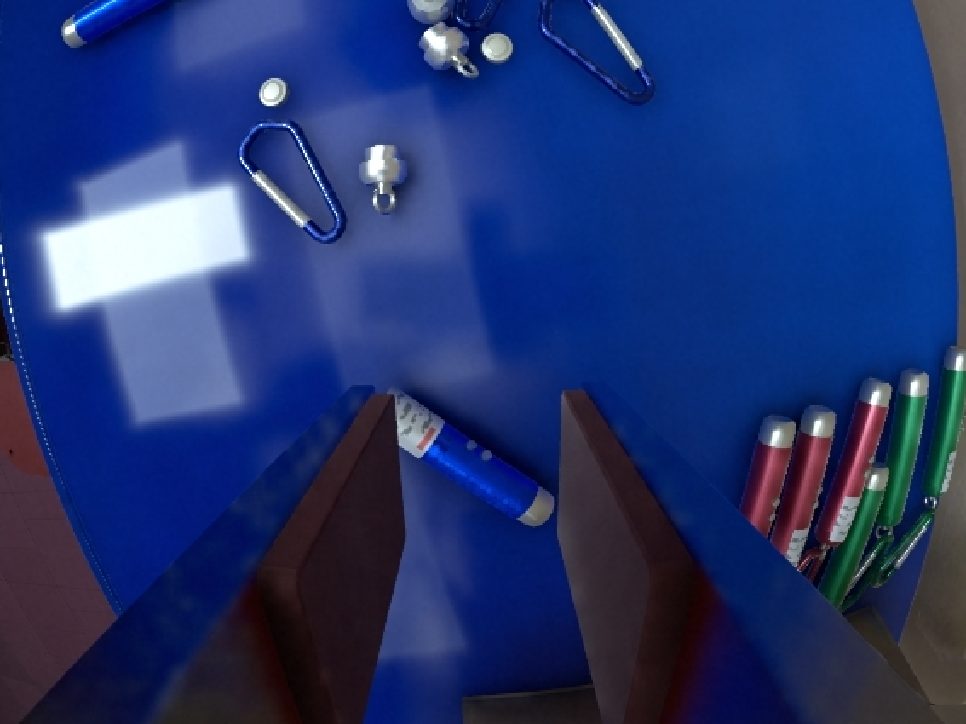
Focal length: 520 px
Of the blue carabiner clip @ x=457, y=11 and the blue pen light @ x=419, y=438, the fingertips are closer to the blue pen light.
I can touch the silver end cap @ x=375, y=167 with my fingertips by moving twenty-eight millimetres left, fifty-one millimetres up and seventy millimetres forward.
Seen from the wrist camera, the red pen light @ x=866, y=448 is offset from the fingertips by one hundred thirty-six millimetres right.
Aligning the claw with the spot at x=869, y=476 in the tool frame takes one hundred forty-five millimetres right and fifty-one millimetres down.
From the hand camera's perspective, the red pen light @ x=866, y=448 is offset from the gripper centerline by thirty-seven millimetres down.
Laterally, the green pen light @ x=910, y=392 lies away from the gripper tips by one hundred fifty-nine millimetres right.
